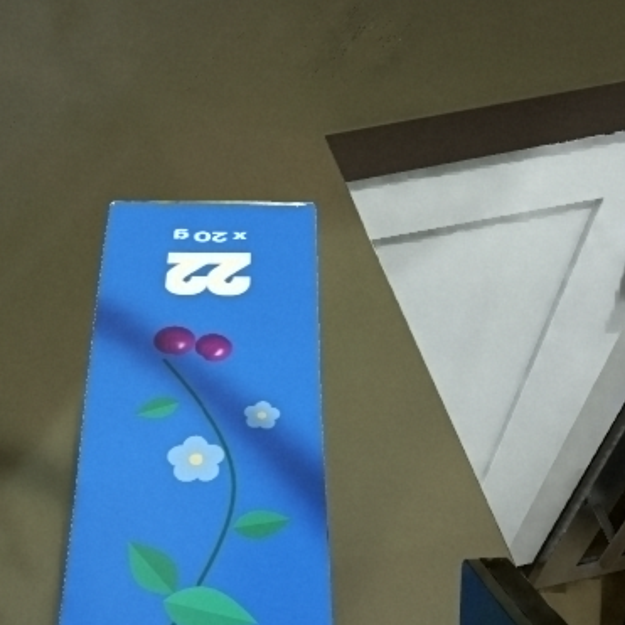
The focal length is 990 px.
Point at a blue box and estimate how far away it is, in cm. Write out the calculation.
Location: (159, 588)
Edges: (75, 480), (324, 480)
Size in pixels = 324 - 75 = 249 px
True size ≈ 5.6 cm
Depth = focal length × true size / size in pixels = 990 × 5.6 / 249 = 22.3 cm
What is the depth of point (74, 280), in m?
0.479
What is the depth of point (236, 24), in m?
0.593
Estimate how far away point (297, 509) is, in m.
0.214
